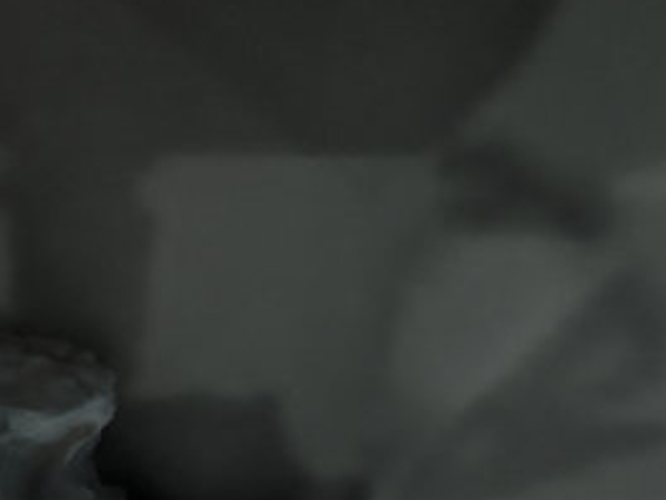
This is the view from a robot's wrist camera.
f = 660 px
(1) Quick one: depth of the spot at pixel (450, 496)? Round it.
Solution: 11 centimetres
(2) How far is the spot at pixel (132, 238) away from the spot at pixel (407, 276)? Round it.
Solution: 4 centimetres
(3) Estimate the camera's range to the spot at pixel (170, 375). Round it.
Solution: 9 centimetres
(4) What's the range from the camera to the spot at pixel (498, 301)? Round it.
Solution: 10 centimetres
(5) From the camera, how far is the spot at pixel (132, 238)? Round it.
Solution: 9 centimetres
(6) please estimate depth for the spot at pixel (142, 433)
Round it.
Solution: 10 centimetres
